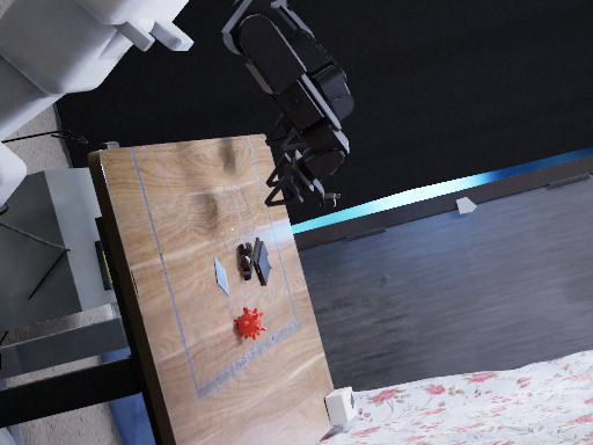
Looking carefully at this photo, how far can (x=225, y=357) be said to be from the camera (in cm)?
425.9

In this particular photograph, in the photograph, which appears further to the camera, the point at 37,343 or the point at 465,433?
the point at 37,343

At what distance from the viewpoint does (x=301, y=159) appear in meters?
4.449

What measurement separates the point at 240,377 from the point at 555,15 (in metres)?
2.231

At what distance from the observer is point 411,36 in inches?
245.90

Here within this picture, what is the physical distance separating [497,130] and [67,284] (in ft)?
5.000

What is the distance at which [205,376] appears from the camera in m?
4.075

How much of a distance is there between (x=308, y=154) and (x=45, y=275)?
1206 millimetres

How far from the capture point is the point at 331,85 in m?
4.718

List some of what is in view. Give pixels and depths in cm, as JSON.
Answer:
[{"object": "red spiky ball", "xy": [250, 325], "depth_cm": 439.4}, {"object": "black spray cap", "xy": [244, 253], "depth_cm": 457.5}, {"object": "light blue rectangle", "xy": [219, 272], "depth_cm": 437.2}, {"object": "white box", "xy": [337, 410], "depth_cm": 506.1}, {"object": "clear bottle", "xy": [234, 205], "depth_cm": 450.1}]

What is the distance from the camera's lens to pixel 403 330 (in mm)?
6394

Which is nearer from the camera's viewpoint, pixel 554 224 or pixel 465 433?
pixel 465 433

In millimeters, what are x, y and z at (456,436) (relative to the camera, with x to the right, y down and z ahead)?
(350, 466, 4557)

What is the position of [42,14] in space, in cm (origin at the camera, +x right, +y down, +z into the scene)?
(-53.2, -43.5, 437.3)

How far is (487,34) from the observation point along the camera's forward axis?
620.5 centimetres

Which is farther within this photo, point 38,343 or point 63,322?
point 63,322

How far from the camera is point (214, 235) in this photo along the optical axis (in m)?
4.434

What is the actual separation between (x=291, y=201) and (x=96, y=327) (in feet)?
3.415
